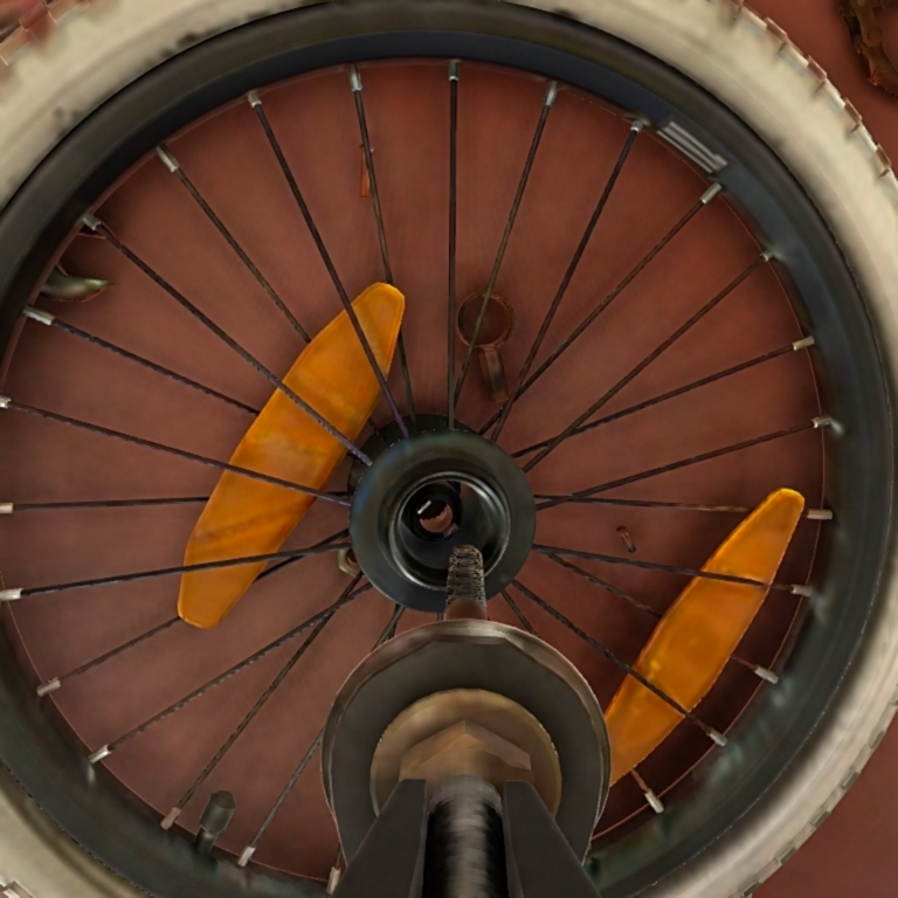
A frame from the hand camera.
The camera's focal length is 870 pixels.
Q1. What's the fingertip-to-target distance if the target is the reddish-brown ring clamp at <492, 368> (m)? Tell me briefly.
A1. Estimated at 0.225m.

